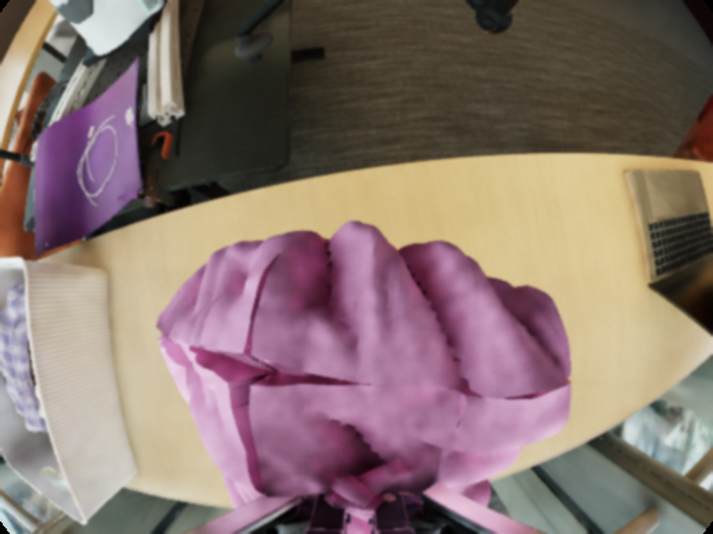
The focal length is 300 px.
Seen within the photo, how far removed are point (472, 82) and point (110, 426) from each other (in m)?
1.62

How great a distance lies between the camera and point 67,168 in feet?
1.01

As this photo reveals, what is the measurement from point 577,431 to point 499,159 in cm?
42.6

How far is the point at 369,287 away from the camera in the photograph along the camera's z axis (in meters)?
0.09

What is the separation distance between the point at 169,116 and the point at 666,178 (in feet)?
2.72

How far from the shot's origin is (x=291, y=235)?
0.388ft

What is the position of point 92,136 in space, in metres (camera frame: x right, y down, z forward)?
(-0.419, -0.206, 0.316)

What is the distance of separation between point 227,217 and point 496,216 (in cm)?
33.5

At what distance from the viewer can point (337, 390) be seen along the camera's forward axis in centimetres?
8.6

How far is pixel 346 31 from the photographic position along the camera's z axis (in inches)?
44.89

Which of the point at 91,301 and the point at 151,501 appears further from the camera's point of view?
the point at 151,501

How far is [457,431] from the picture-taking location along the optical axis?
0.309 ft

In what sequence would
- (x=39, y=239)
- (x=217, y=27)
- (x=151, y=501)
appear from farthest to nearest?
(x=151, y=501)
(x=217, y=27)
(x=39, y=239)

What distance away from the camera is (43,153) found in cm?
29.0

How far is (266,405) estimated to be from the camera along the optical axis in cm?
8.2

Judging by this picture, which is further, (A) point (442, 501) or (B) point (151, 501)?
(B) point (151, 501)

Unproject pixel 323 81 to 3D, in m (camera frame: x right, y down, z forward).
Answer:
(-0.141, -0.803, 1.129)

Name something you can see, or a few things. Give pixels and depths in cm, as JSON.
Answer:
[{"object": "laptop", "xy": [667, 193], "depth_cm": 32.7}, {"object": "white basket", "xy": [77, 334], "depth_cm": 27.6}, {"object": "pink cloth", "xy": [347, 335], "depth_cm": 9.0}, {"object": "purple sheet", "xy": [64, 189], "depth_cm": 30.6}]
